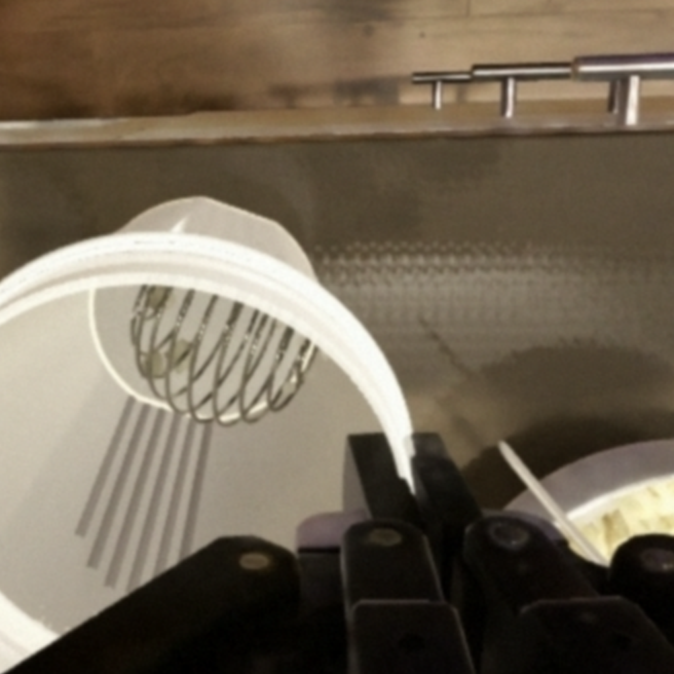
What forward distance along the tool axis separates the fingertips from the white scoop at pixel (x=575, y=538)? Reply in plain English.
Depth-wise, along the approach, the white scoop at pixel (x=575, y=538) lies in front of the fingers by 7.3 cm.

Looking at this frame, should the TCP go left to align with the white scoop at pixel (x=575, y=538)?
No

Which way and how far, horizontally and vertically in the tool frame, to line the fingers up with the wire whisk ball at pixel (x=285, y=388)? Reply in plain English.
The alignment correction needed for the wire whisk ball at pixel (x=285, y=388) in the tool frame is 1.5 cm to the left and 1.1 cm down.

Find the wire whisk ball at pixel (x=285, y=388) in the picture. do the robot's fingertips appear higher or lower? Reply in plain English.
The robot's fingertips are lower in the picture.

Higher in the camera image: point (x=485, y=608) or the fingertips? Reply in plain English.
The fingertips are higher in the camera image.

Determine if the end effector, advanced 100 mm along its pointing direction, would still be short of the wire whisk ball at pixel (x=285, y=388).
No

